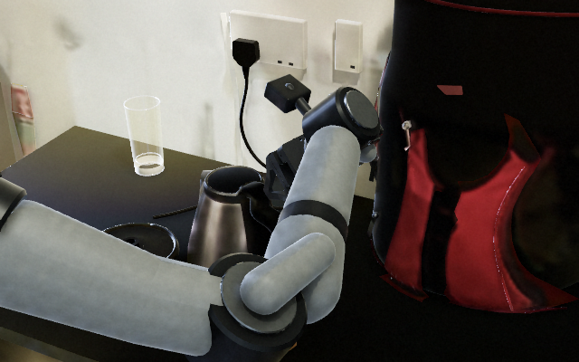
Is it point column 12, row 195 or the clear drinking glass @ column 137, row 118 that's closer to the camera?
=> Point column 12, row 195
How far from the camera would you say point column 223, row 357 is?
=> Around 64.2cm
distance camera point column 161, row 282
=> Around 62.4cm
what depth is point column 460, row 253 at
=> Around 120.7cm
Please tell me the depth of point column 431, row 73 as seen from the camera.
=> Around 119.9cm
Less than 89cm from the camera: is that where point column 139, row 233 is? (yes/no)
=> No
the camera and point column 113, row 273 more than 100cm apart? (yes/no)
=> No
